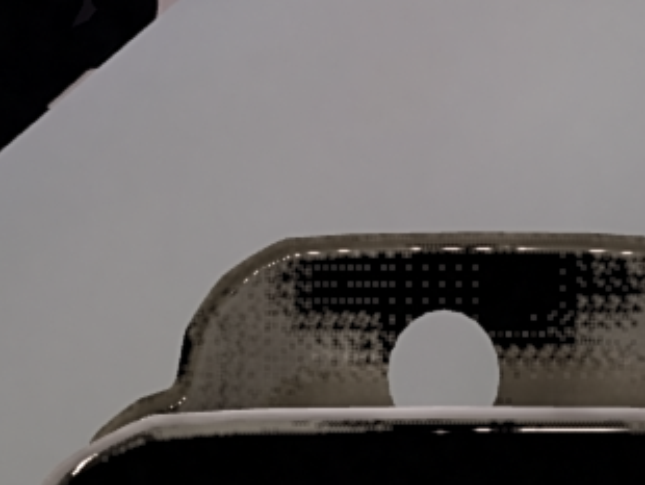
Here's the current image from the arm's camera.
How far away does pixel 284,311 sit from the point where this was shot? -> Approx. 12.1 cm.
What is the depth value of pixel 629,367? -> Approx. 11.8 cm.
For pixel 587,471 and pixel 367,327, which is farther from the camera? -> Pixel 367,327.
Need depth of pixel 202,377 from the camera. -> Approx. 12.1 cm.
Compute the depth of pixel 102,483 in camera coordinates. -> Approx. 7.8 cm.
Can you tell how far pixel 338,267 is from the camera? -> Approx. 12.1 cm.
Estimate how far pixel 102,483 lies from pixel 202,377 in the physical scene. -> Approx. 4.4 cm.
